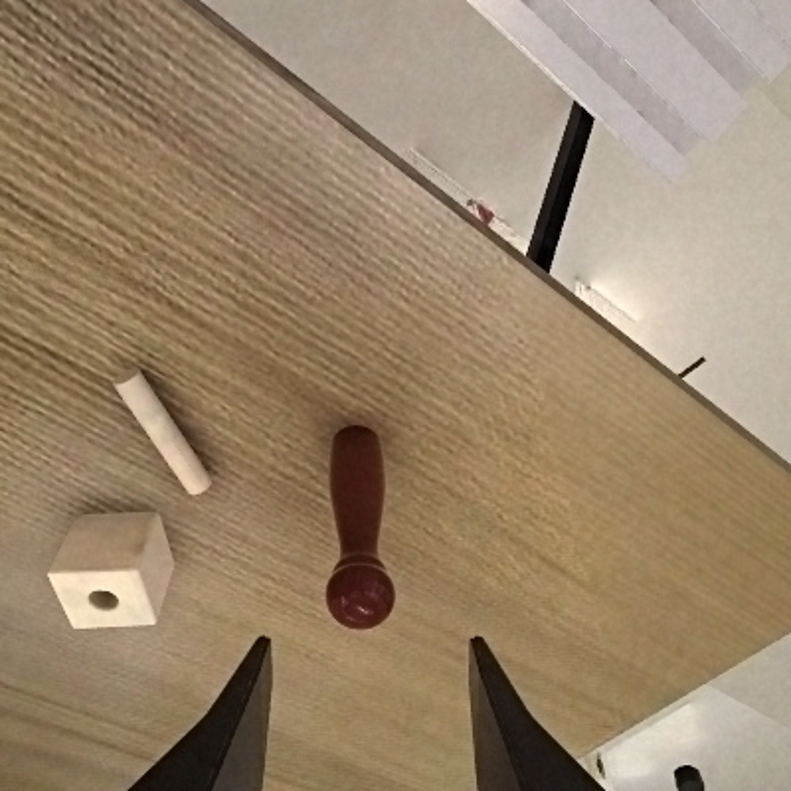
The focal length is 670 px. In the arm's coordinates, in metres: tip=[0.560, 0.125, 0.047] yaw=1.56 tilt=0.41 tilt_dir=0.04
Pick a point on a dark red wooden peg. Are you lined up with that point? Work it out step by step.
Dark red wooden peg: pixel (351, 594)
Going straight down, the gripper lands at: (369, 576)
Error right in the picture ≈ -0.005 m
Error up in the picture ≈ -0.002 m
Picture right, in the arm's axes = (cos(yaw), sin(yaw)) = (cos(1.56), sin(1.56)) = (0.011, 1.000)
Picture up, in the arm's axes = (-sin(yaw), cos(yaw)) = (-1.000, 0.011)
Move = error right * picture right + error up * picture up = -0.005 * (0.011, 1.000) + (-0.002) * (-1.000, 0.011) = (0.002, -0.005) m
Goal = tip + move = (0.560, 0.125) + (0.002, -0.005) = (0.562, 0.120) m
Length of the move = sqrt(0.002^2 + (-0.005)^2) = 0.005 m
Lined up (within 0.02 m)? 0.005 < 0.02, so yes
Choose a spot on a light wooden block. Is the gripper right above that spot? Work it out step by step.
Light wooden block: pixel (131, 564)
Going straight down, the gripper lands at: (369, 576)
Error right in the picture ≈ -0.079 m
Error up in the picture ≈ -0.037 m
Picture right, in the arm's axes = (cos(yaw), sin(yaw)) = (cos(1.56), sin(1.56)) = (0.011, 1.000)
Picture up, in the arm's axes = (-sin(yaw), cos(yaw)) = (-1.000, 0.011)
Move = error right * picture right + error up * picture up = -0.079 * (0.011, 1.000) + (-0.037) * (-1.000, 0.011) = (0.036, -0.079) m
Goal = tip + move = (0.560, 0.125) + (0.036, -0.079) = (0.596, 0.046) m
Length of the move = sqrt(0.036^2 + (-0.079)^2) = 0.087 m
Lined up (within 0.02 m)? 0.087 >= 0.02, so no
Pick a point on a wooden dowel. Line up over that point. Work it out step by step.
Wooden dowel: pixel (176, 443)
Going straight down, the gripper lands at: (369, 576)
Error right in the picture ≈ -0.062 m
Error up in the picture ≈ -0.001 m
Picture right, in the arm's axes = (cos(yaw), sin(yaw)) = (cos(1.56), sin(1.56)) = (0.011, 1.000)
Picture up, in the arm's axes = (-sin(yaw), cos(yaw)) = (-1.000, 0.011)
Move = error right * picture right + error up * picture up = -0.062 * (0.011, 1.000) + (-0.001) * (-1.000, 0.011) = (0.000, -0.062) m
Goal = tip + move = (0.560, 0.125) + (0.000, -0.062) = (0.560, 0.063) m
Length of the move = sqrt(0.000^2 + (-0.062)^2) = 0.062 m
Lined up before moving (within 0.02 m)? 0.062 >= 0.02, so no
